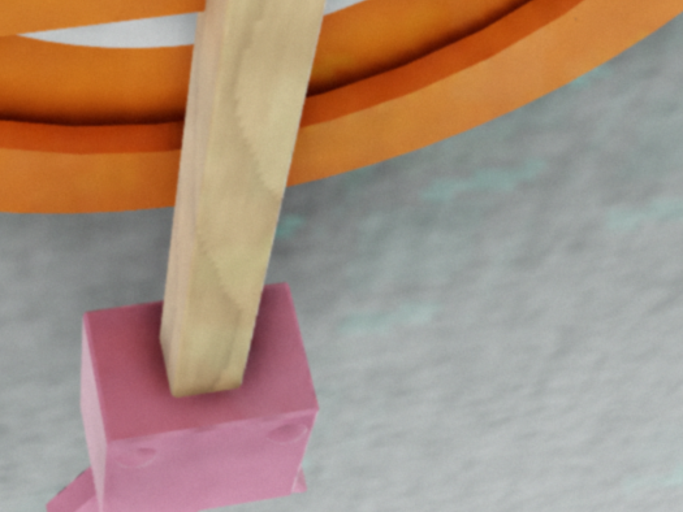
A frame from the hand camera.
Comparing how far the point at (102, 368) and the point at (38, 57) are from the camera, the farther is the point at (102, 368).
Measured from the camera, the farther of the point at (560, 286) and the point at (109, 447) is the point at (560, 286).
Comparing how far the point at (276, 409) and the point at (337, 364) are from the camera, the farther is the point at (337, 364).
